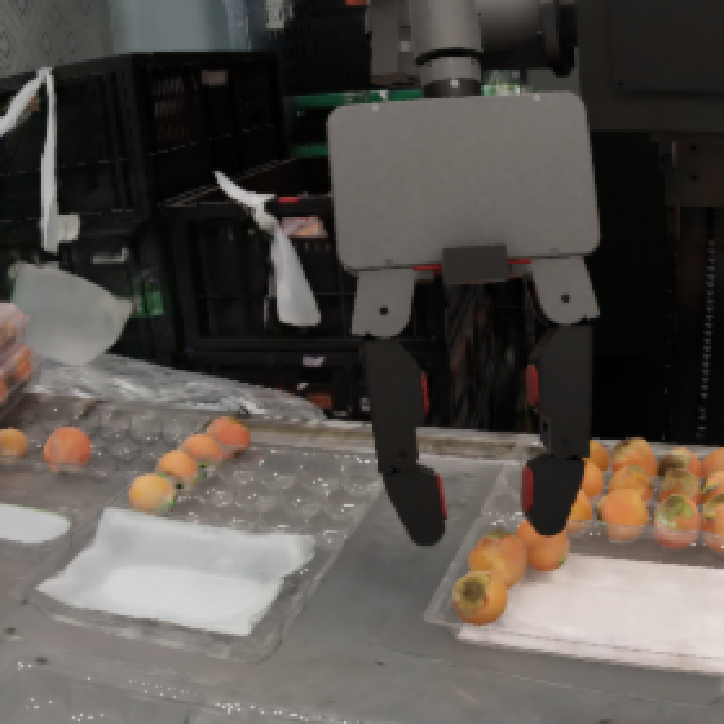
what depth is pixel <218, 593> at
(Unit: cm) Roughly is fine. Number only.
64
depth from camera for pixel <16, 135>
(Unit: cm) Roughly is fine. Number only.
116
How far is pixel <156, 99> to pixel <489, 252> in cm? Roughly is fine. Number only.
81
